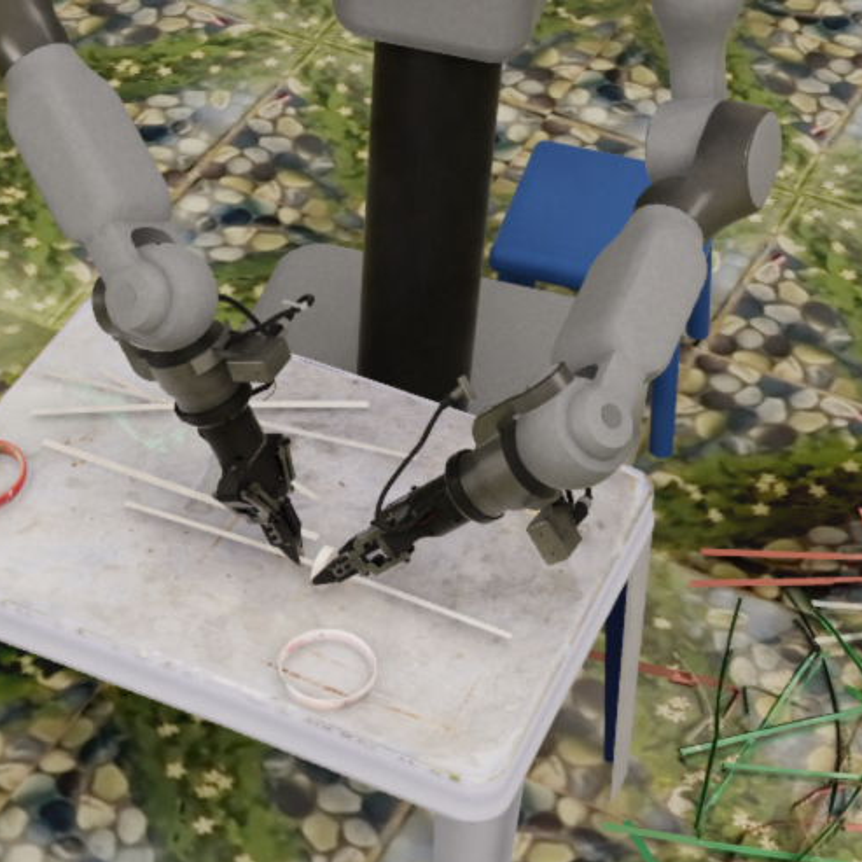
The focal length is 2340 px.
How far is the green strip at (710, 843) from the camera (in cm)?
255.5
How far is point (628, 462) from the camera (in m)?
2.838
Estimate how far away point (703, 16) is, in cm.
209.9
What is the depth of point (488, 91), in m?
2.328
